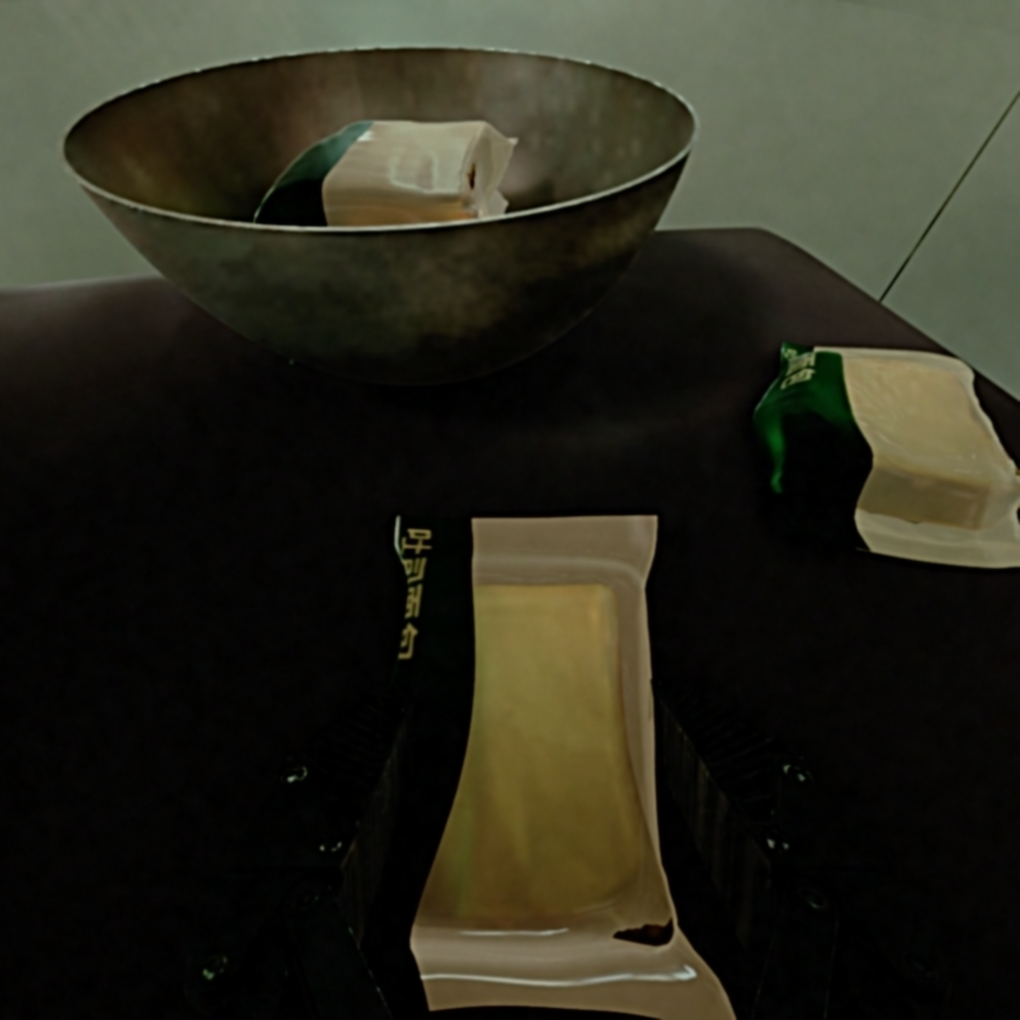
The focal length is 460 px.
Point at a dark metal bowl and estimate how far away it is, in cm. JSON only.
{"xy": [615, 141], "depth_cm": 28.3}
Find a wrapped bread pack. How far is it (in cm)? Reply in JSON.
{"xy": [529, 698], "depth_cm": 14.9}
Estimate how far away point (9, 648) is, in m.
0.20
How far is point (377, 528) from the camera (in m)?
0.24
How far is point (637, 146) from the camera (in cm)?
26.8
